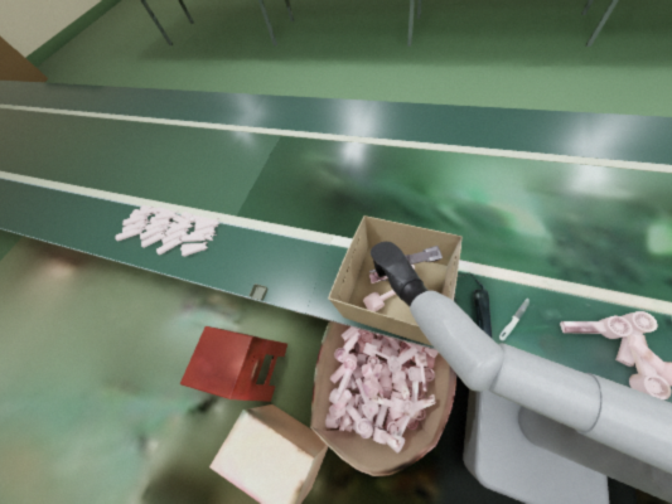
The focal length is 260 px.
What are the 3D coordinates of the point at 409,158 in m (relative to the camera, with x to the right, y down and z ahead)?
(0.363, -0.457, 1.246)

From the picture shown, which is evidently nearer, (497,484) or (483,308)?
(483,308)

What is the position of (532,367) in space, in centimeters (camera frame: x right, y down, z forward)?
(30.5, 17.7, 38.5)

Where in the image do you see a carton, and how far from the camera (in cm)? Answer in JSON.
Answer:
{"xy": [274, 475], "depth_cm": 110.7}

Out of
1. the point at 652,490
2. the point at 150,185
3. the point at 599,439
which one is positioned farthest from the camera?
the point at 150,185

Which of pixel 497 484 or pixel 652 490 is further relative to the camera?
pixel 497 484

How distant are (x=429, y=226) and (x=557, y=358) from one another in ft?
1.99

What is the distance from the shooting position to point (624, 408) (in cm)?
33.3

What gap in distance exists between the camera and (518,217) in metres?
1.01

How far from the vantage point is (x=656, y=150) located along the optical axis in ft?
3.35

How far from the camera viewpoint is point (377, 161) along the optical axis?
1.27 metres

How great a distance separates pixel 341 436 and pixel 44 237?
1.82 m

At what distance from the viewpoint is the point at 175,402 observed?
1661 mm

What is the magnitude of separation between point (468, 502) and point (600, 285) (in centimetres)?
116.0

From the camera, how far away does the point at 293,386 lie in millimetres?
1574

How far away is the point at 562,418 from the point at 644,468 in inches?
17.92

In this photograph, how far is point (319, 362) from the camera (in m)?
1.14

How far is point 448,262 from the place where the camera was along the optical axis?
3.091 ft
